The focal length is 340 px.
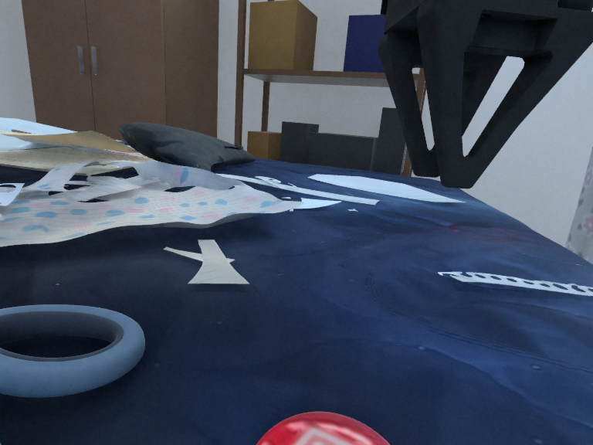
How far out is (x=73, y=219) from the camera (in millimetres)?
245

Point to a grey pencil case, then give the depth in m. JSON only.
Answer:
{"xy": [169, 144], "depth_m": 0.497}

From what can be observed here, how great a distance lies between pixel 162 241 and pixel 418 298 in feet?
0.529

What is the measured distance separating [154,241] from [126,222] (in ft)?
0.096

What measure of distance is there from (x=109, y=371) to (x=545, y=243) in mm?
333

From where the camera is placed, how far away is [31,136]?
0.500 meters

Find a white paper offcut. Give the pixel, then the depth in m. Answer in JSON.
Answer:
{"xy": [402, 189], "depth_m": 0.495}

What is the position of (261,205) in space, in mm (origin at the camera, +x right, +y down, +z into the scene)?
(-30, -14, 298)

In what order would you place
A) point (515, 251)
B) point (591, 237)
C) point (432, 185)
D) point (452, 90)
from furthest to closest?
point (591, 237)
point (432, 185)
point (515, 251)
point (452, 90)

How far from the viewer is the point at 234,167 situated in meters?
0.596

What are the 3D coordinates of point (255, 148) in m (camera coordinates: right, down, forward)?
(-0.229, -0.409, 1.909)

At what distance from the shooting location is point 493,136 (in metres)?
0.155

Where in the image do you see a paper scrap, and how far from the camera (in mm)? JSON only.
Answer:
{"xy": [210, 270], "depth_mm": 182}

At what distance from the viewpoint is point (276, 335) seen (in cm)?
13.7

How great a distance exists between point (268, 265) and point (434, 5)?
0.147 m

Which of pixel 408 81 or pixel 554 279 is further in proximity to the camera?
pixel 554 279

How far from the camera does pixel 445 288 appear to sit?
19.5 centimetres

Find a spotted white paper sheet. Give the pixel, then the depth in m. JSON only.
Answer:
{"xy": [181, 208], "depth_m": 0.286}

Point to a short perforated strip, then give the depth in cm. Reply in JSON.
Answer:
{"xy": [503, 278], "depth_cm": 20.5}

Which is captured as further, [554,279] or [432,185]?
[432,185]

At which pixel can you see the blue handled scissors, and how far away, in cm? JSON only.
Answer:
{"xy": [45, 382], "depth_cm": 9.2}

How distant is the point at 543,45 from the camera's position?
0.440ft

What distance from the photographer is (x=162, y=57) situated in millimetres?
1741
